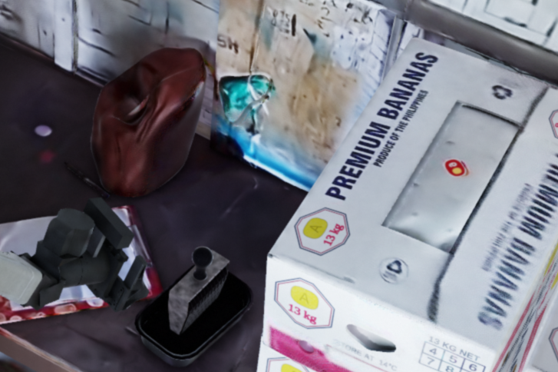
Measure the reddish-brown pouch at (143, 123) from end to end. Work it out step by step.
Physical span ~ 28.1 cm
Edges: (126, 196), (163, 47)
Span in pixels = sqrt((163 - 126)**2 + (196 - 47)**2) = 154 px
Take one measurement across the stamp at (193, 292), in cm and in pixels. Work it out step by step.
Physical span ~ 15.3 cm
Edges: (172, 330), (217, 253)
Span in pixels = sqrt((217 - 172)**2 + (330 - 253)**2) = 89 px
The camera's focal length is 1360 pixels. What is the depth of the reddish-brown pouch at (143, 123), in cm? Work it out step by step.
Distance = focal length * physical span / span in pixels = 1360 * 28.1 / 154 = 248.2 cm
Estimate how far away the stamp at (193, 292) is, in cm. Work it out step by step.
Distance = focal length * physical span / span in pixels = 1360 * 15.3 / 89 = 233.8 cm
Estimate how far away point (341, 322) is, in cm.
193.2
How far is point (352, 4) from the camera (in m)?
2.204
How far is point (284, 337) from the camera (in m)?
2.038
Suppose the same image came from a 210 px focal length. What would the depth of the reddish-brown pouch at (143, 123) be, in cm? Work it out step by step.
Distance = focal length * physical span / span in pixels = 210 * 28.1 / 154 = 38.3 cm
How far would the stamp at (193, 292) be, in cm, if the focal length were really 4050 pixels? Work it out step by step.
Distance = focal length * physical span / span in pixels = 4050 * 15.3 / 89 = 696.2 cm
